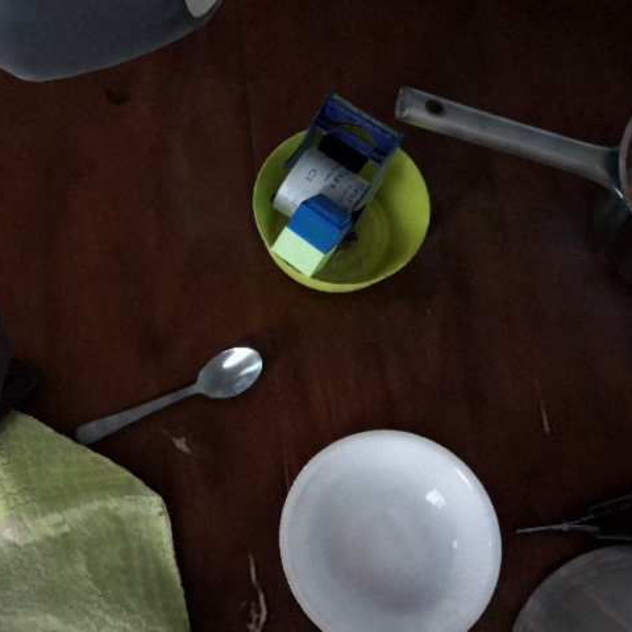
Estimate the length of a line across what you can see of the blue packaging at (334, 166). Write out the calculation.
Actual span ≈ 6.1 cm
Opposite edges: (299, 145), (376, 192)
Apparent span = √((376 − 299)² + (192 − 145)²) = 90 px
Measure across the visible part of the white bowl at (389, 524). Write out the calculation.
Actual span ≈ 13.7 cm
Opposite edges: (280, 530), (500, 530)
Apparent span = 500 − 280 = 220 px
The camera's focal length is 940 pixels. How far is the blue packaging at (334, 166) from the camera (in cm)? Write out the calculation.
Distance from the camera = focal length × actual span ÷ apparent span = 940 × 6.1 ÷ 90 = 63.7 cm
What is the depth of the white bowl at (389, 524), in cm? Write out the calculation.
Distance from the camera = focal length × actual span ÷ apparent span = 940 × 13.7 ÷ 220 = 58.5 cm
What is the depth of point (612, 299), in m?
0.673
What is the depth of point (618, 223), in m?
0.636
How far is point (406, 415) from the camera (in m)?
0.641
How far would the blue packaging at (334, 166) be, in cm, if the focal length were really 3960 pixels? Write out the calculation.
Distance from the camera = focal length × actual span ÷ apparent span = 3960 × 6.1 ÷ 90 = 268.4 cm
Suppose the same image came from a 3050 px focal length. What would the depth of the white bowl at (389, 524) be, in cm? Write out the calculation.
Distance from the camera = focal length × actual span ÷ apparent span = 3050 × 13.7 ÷ 220 = 189.9 cm
